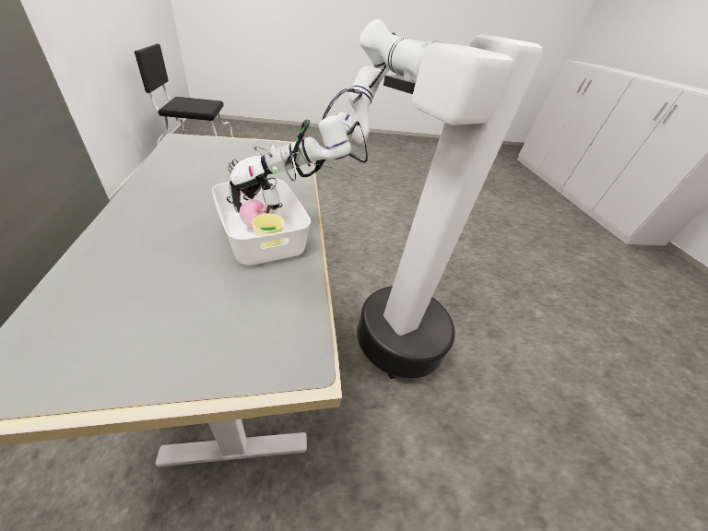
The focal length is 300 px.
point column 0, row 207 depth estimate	1200 millimeters
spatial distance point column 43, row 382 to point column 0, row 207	1288 millimeters
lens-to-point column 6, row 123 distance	1219 millimeters
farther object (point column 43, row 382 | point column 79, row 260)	point column 79, row 260
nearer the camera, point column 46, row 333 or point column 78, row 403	point column 78, row 403
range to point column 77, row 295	604 millimeters
